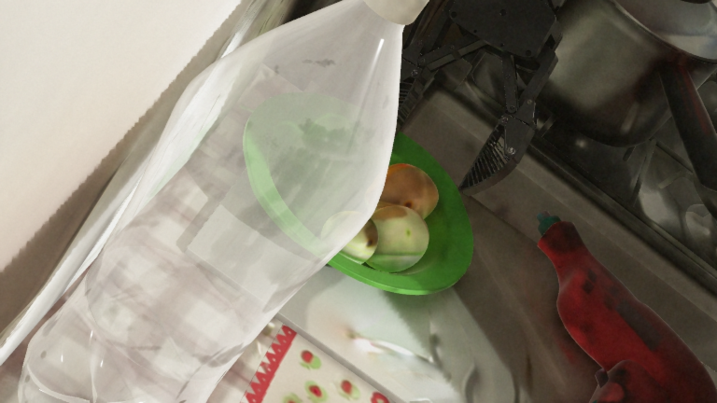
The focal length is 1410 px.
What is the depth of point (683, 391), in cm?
109.5
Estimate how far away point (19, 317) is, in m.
0.72
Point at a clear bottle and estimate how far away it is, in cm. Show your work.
Pixel: (265, 228)
Opposite edges: (143, 172), (312, 276)
Span in the image = √((312 - 143)² + (276 - 172)²) = 198 px
Physical span ≈ 10.0 cm
Depth = focal length · physical span / span in the image = 1410 · 10.0 / 198 = 71.2 cm
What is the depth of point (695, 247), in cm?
135.0
